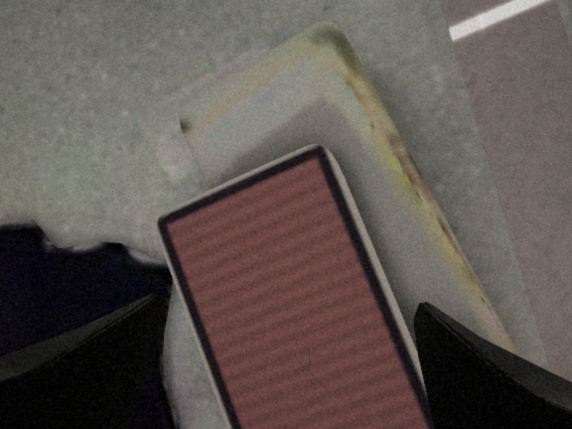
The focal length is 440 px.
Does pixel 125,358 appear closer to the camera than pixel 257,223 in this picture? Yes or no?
Yes.
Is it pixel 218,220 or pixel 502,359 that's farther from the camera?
Pixel 218,220.
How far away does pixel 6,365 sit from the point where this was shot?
3.5 inches.
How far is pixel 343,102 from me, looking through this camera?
7.1 inches.
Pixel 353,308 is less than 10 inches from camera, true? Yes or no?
Yes.
